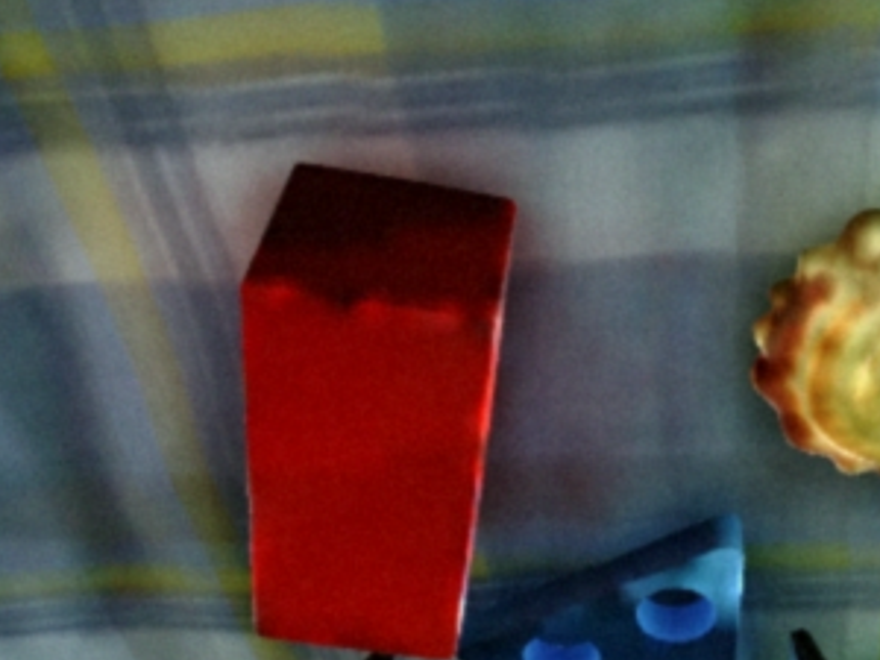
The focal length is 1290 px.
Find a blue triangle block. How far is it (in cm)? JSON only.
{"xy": [646, 649], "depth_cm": 21.2}
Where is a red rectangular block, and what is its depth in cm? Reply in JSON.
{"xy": [379, 409], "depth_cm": 15.2}
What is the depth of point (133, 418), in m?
0.189
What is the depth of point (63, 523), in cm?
20.5
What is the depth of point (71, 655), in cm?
22.7
